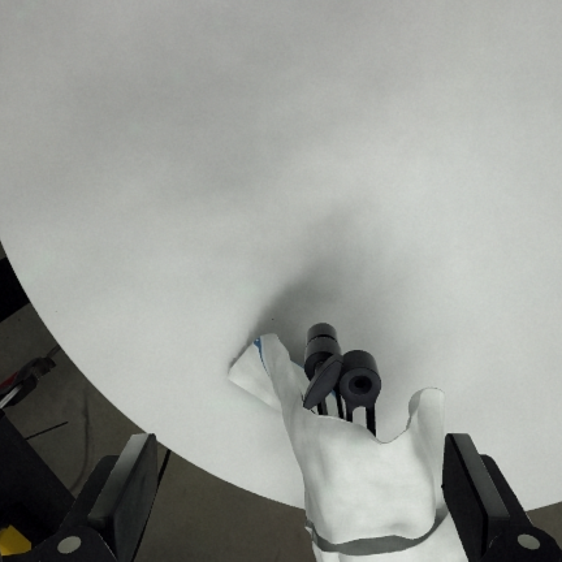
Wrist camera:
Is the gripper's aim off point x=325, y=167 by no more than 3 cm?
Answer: nope
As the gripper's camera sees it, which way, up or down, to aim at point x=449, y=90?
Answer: up
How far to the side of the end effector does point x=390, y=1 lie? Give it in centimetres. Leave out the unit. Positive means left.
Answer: -8.3
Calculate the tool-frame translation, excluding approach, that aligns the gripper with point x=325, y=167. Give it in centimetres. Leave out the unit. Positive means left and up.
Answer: -2.6, 4.1
